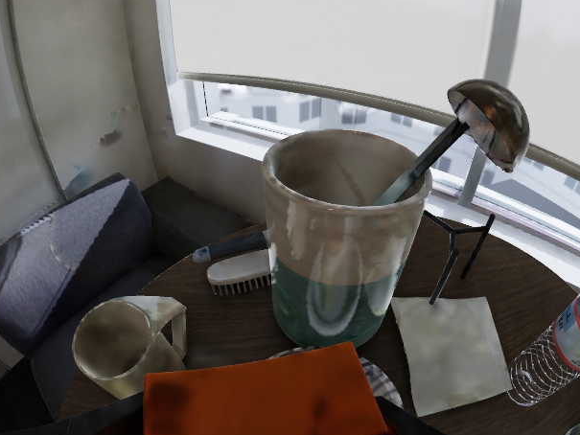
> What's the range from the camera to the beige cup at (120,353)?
~24.7 cm
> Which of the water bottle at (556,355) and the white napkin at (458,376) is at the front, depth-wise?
the water bottle
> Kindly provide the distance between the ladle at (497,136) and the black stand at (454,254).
~12.7 cm
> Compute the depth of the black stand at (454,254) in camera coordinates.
~24.8 cm
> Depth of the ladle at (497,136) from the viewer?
~16.0 cm
